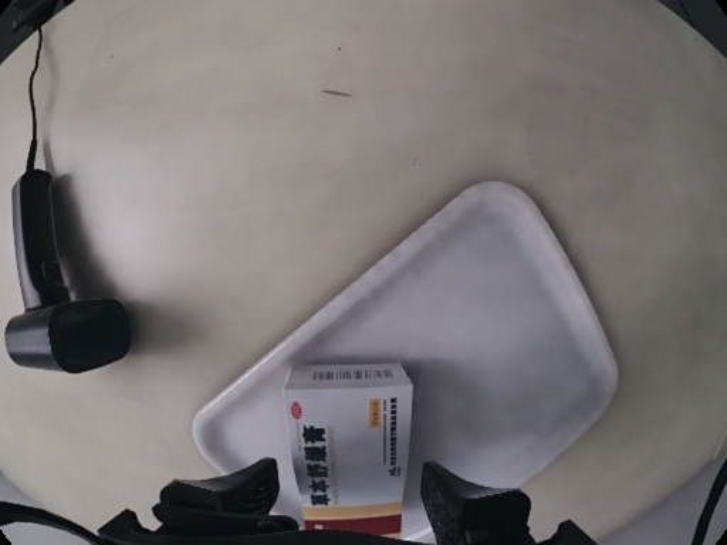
How do the spot at x=587, y=215 and the spot at x=342, y=381 compare, which is closer to the camera? spot at x=342, y=381
Figure out whether the spot at x=381, y=388 or the spot at x=624, y=234 is nearer the camera. spot at x=381, y=388
Depth reading at the spot at x=497, y=60? Give it in inches. Just the number. 5.9
how far apart the spot at x=253, y=285 and the spot at x=381, y=388
Give it in inches. Just the number. 3.5
depth of the spot at x=253, y=285
Give it in inches. Just the number. 6.4
please estimate depth for the spot at x=567, y=283
Give it in inches. Just the number. 6.1
What's the as-the-crow-flies distance from the spot at x=624, y=234 to the spot at x=342, y=381? Give it in inches. Just the number. 8.4
